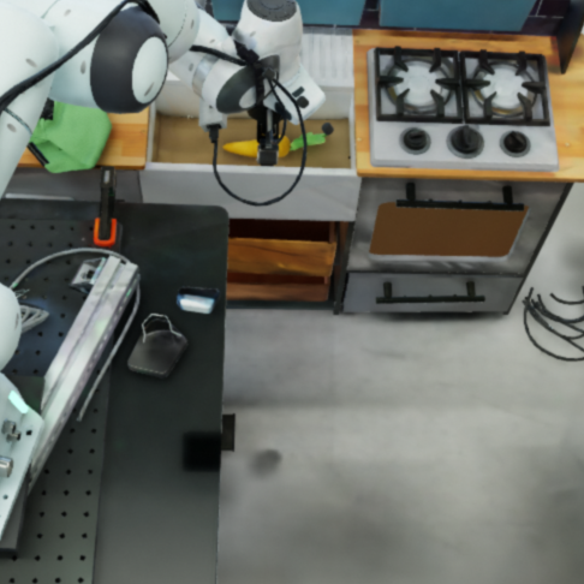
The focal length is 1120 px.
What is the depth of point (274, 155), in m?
1.72
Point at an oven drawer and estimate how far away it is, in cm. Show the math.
Location: (367, 285)
Edge pixels: (344, 292), (515, 292)
Apparent size = 515 − 344 = 171 px
True size ≈ 33.1 cm
Distance from the camera = focal length × true size / apparent size = 1120 × 33.1 / 171 = 216.8 cm
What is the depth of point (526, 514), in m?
2.11
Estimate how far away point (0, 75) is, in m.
1.02
